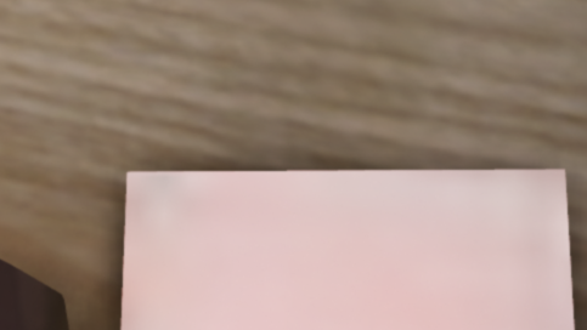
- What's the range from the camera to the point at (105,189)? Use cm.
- Roughly 12.0 cm from the viewpoint.
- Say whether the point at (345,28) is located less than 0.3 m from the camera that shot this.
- Yes
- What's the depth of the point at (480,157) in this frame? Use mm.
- Approximately 120 mm.
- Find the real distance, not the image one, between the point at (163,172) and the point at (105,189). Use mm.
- Roughly 13 mm.
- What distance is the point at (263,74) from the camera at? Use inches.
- It's about 4.9 in away.
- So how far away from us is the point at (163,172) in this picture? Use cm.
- Maybe 11.1 cm.
